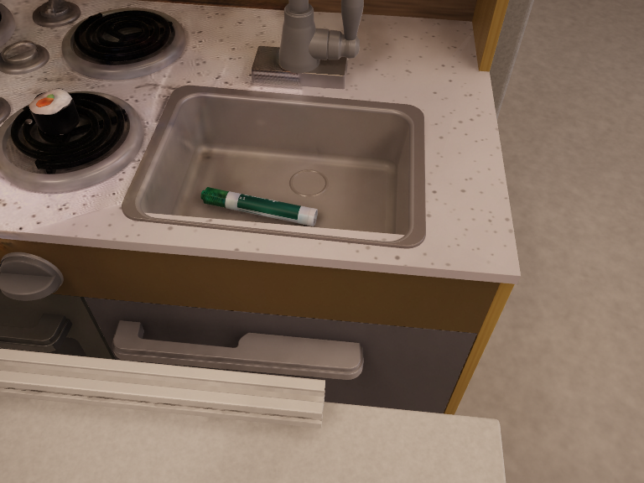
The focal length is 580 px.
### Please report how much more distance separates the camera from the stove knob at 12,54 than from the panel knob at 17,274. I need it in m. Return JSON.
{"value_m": 0.104}

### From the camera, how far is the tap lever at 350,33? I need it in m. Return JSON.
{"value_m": 0.577}

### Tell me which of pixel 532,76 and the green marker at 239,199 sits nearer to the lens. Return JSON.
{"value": "green marker at 239,199"}

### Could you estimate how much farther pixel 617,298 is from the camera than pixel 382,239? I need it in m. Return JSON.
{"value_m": 0.706}

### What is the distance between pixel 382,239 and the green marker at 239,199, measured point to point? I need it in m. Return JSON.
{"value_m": 0.167}

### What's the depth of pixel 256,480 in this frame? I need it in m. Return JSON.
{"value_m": 0.305}

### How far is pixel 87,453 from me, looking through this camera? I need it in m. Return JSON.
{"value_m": 0.312}

